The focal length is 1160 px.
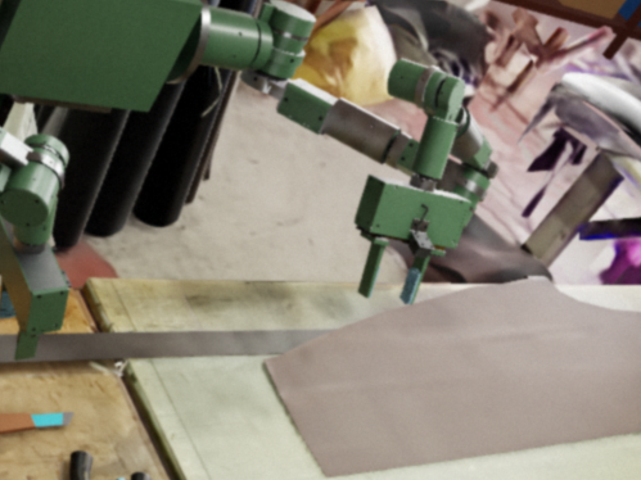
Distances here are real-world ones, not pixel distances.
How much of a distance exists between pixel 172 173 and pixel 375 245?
170.4cm

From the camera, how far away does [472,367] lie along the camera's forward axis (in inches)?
78.27

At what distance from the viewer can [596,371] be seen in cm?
219.3

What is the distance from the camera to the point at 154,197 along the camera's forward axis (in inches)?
127.71

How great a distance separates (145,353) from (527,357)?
79.3cm

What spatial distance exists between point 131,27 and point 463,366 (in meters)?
0.79

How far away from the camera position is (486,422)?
6.201 feet

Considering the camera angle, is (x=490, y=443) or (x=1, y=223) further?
(x=490, y=443)

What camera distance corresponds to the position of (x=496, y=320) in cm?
214.3

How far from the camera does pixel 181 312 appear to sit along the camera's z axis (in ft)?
5.66

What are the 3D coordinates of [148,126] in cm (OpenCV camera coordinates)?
(-43.8, -29.0, 297.8)

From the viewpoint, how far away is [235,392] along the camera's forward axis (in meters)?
1.65

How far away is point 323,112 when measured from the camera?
190.6 cm

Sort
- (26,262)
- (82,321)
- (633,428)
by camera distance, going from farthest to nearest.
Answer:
(633,428)
(82,321)
(26,262)

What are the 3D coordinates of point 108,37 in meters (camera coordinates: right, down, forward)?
(-0.300, -0.286, 1.658)

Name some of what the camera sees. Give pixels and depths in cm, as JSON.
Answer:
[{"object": "long flat grey strip", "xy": [261, 339], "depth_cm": 176.7}, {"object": "black-handled pliers", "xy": [81, 469], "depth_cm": 140.5}]

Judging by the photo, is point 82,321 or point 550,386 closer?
point 82,321

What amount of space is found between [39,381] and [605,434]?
103.8 cm
